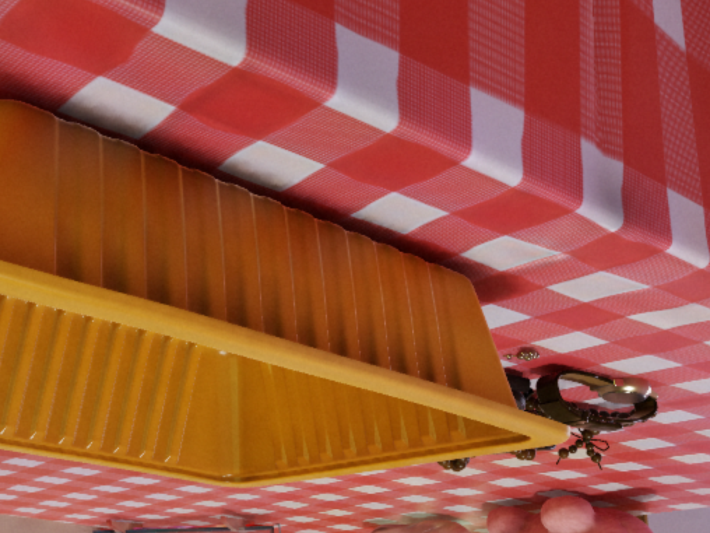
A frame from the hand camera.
**Question:** 0.06m wide hole, the dark brown looped band at column 551, row 393 pass or not
**Answer:** Yes.

**Question:** Which is more close to camera, the dark brown looped band at column 551, row 393 or the orange plastic tray? Answer in a sentence.
**Answer:** The orange plastic tray is in front.

